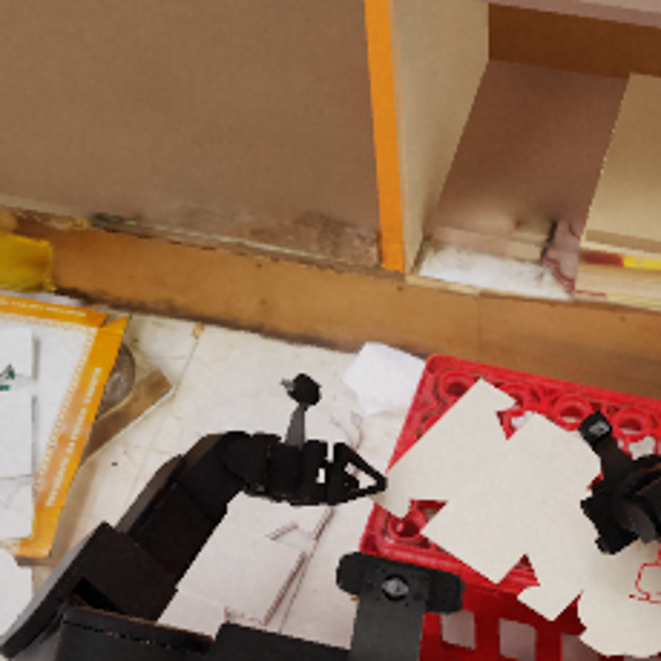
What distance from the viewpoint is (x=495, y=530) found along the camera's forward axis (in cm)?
212.3

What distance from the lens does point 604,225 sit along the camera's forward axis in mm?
2299

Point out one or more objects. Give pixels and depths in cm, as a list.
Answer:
- brown strip (127, 415): 252.3 cm

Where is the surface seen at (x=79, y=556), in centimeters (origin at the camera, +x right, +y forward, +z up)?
(-24.2, 188.2, -21.7)

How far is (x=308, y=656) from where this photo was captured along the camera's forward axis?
145.2 centimetres

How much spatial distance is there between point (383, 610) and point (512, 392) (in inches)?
33.47

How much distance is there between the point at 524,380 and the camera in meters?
2.252

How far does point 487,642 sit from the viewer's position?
2.189 m

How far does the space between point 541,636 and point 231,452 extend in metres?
0.408

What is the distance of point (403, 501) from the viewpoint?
2.156 metres

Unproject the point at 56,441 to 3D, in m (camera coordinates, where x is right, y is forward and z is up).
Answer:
(-0.345, 2.460, -0.139)

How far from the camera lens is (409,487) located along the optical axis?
2.167m

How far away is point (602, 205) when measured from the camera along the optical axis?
2320 mm
